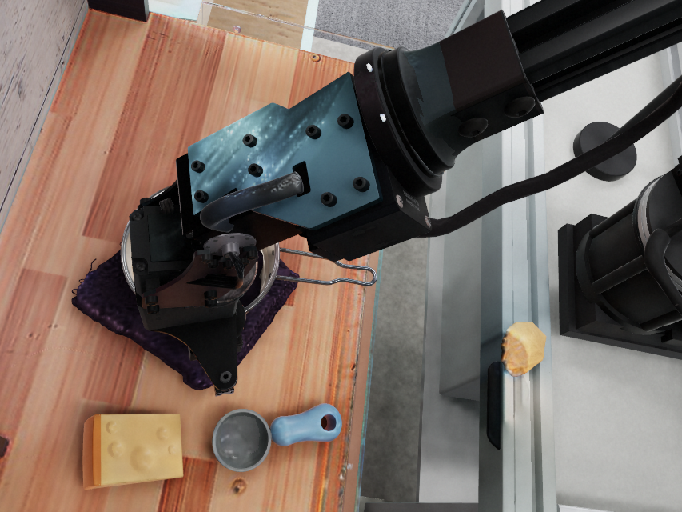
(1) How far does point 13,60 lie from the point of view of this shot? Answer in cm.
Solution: 36.4 cm
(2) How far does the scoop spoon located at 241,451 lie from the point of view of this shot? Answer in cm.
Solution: 38.1 cm
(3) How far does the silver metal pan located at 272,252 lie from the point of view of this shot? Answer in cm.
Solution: 40.1 cm
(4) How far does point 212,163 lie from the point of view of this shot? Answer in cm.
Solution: 21.0 cm
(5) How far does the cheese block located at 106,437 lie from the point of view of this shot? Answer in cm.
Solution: 34.1 cm
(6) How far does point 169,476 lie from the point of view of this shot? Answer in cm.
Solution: 36.2 cm
